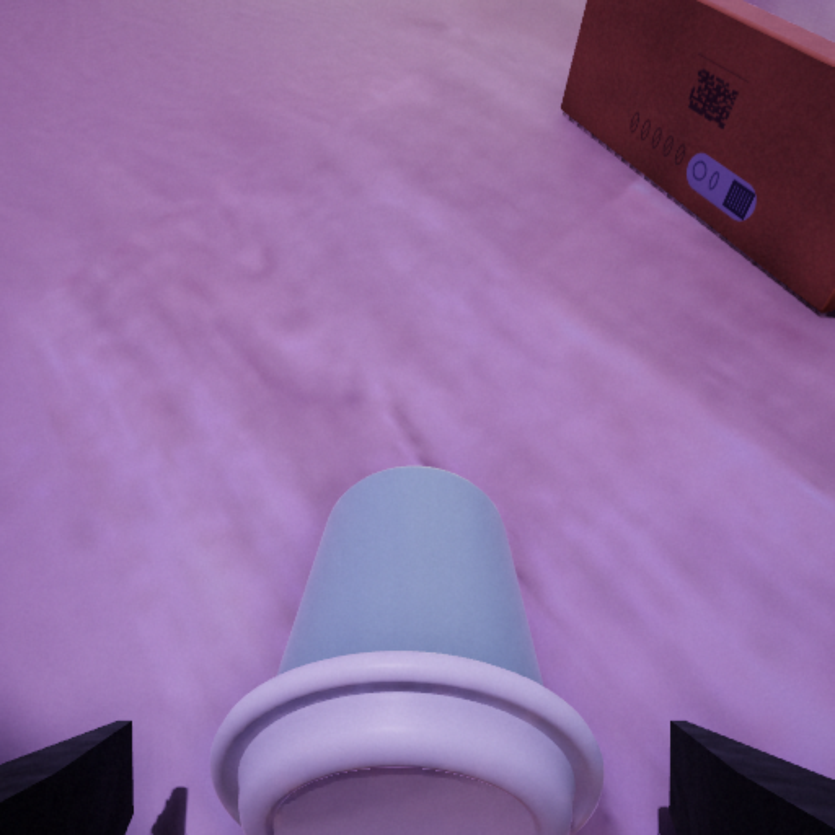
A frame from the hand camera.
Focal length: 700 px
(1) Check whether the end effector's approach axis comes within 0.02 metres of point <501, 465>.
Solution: no
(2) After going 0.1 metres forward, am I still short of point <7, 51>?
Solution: yes
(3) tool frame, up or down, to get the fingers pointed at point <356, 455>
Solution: For pointing at point <356, 455>, the required vertical shift in gripper coordinates is up.
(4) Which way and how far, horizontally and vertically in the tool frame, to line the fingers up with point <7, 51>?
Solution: Aligning the claw with point <7, 51> in the end effector's frame takes 0.135 metres to the left and 0.154 metres up.
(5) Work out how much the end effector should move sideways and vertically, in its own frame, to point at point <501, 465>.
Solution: The gripper should go 0.017 metres to the right and 0.028 metres up.
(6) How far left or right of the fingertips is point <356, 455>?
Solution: Roughly 0.009 metres to the left for point <356, 455>.
